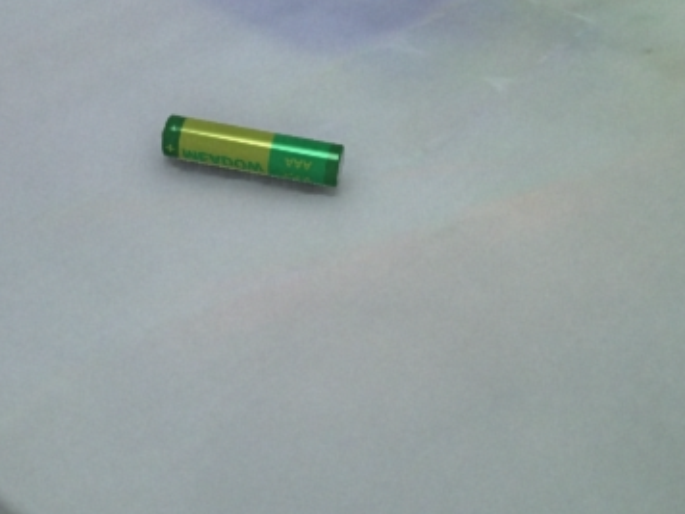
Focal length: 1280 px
Seen from the camera, the yellow-green battery at (179,139) lies at a depth of 11.8 in.
Between the spot at (659,31) and the spot at (635,472), the one closer to the camera is the spot at (635,472).
The distance between the camera and the spot at (343,264) comes out to 11.1 in.
Measured from the camera, the closer of the spot at (8,22) and the spot at (608,405) is the spot at (608,405).
From where the picture was taken, the spot at (385,303) is about 10.8 in away.
The range from the camera to the spot at (483,260) is 11.3 in.
The spot at (635,472) and the yellow-green battery at (179,139) are 5.1 in apart.
The Euclidean distance from the spot at (8,22) to the spot at (385,303) measures 5.8 in.
